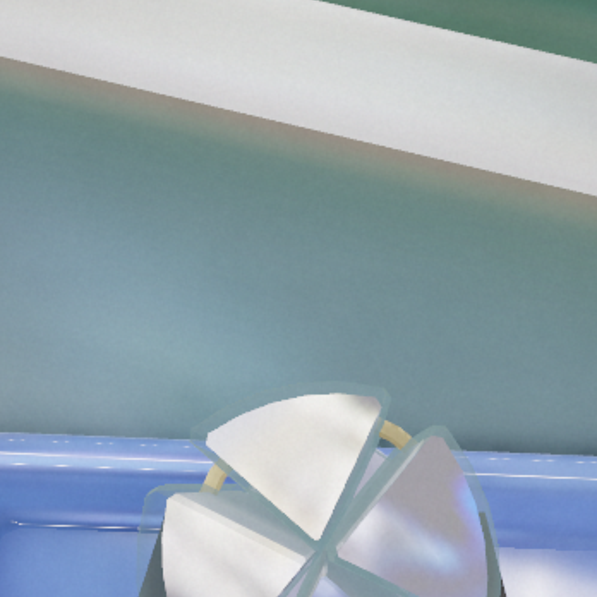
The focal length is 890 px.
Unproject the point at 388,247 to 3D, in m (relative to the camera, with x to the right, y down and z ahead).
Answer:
(0.025, -0.014, 0.248)

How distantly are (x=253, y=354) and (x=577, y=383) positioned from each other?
88 mm

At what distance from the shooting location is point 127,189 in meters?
0.256

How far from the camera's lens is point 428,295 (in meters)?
0.244

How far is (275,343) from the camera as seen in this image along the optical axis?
0.799 feet

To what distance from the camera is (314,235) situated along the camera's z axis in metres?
0.250

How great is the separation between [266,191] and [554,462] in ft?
0.359

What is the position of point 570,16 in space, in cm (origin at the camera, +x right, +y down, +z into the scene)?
(11.4, -11.9, 36.8)

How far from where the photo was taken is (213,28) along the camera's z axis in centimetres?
26.5

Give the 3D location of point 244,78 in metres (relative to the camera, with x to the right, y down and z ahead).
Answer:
(-0.016, -0.064, 0.261)

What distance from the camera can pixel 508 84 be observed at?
256 millimetres

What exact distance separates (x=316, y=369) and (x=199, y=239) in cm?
4.9

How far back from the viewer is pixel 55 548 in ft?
0.763

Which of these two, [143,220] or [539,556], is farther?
[143,220]

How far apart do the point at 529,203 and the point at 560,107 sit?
3.1 centimetres

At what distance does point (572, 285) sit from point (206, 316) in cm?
10.1

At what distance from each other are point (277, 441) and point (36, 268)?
158mm

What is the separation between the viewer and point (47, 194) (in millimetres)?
257

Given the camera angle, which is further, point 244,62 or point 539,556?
point 244,62

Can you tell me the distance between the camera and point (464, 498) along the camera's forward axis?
108mm
